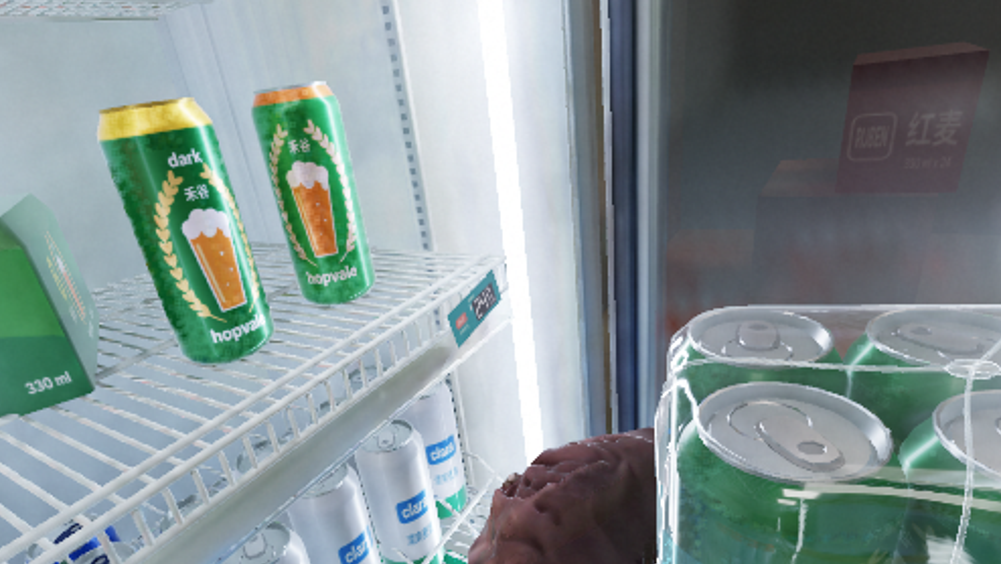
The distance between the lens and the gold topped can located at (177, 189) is 0.333m.
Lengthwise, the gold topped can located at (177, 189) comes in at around 0.163m.
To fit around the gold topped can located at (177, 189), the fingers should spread 0.064m.
